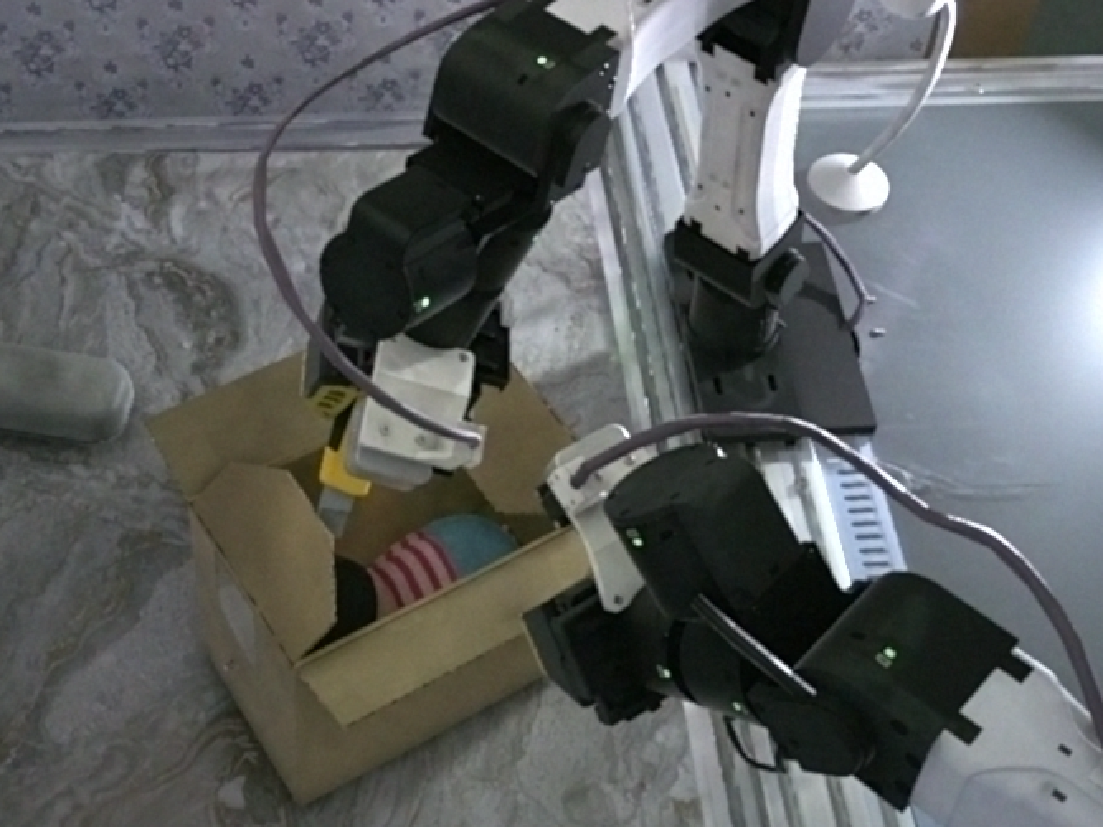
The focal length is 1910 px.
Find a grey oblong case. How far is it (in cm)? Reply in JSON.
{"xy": [103, 392], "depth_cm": 135.7}
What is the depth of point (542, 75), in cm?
91.7
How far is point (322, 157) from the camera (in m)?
1.573
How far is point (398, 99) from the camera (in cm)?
167.4
